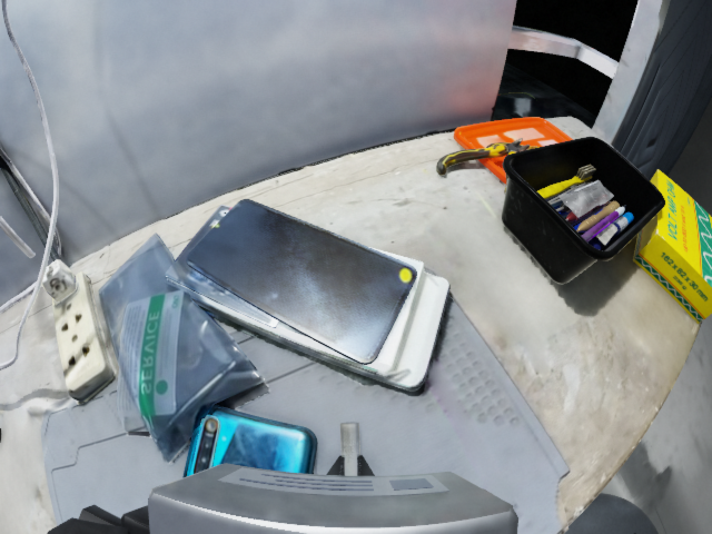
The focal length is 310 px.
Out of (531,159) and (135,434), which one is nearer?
(135,434)

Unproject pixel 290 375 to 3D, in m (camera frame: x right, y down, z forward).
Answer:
(-0.040, 0.067, 0.182)

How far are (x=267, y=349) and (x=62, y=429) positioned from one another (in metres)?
0.193

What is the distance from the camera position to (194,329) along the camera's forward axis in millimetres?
174

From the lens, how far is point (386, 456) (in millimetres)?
153

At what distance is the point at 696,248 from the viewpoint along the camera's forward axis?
0.188 meters

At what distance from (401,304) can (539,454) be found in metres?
0.134

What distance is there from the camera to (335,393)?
17.6 cm

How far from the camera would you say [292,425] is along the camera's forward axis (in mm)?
158

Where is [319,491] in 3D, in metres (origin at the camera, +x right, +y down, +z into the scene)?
(-0.005, 0.032, 0.036)

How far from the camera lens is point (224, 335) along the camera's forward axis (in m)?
0.175

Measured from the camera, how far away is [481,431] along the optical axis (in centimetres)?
15.9

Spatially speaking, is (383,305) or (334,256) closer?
(383,305)

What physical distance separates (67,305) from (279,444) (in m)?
0.227

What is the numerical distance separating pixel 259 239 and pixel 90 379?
0.558 ft

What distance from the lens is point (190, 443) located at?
0.147m
